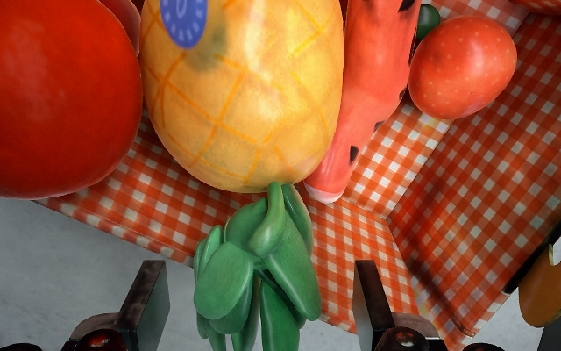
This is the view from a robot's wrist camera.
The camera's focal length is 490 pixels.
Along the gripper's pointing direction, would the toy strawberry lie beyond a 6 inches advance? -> No.
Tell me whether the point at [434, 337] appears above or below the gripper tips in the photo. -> Below.
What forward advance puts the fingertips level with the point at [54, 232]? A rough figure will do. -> 5 inches.
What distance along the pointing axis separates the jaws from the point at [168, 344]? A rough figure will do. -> 5 inches.
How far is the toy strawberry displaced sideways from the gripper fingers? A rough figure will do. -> 3 inches to the right.
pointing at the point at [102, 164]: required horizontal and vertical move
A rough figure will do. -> 2 inches to the left, then 2 inches up.
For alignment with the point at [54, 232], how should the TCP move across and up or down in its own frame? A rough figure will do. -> 5 inches to the left, then 2 inches down.
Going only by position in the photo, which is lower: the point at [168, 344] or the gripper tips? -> The point at [168, 344].
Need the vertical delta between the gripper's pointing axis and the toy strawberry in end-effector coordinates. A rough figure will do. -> 3 inches up.
